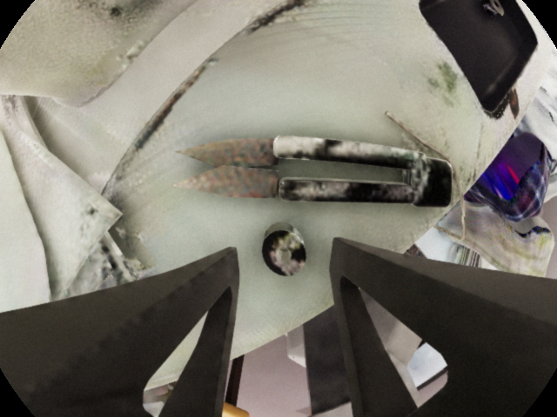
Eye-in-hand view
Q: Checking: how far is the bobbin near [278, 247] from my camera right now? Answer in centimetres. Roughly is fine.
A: 8
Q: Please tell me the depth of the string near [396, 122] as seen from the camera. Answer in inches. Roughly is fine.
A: 3
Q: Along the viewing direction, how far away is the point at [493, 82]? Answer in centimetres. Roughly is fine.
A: 7
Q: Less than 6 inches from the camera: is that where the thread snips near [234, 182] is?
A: yes
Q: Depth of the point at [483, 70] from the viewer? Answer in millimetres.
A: 75
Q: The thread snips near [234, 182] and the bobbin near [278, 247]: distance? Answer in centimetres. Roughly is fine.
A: 3
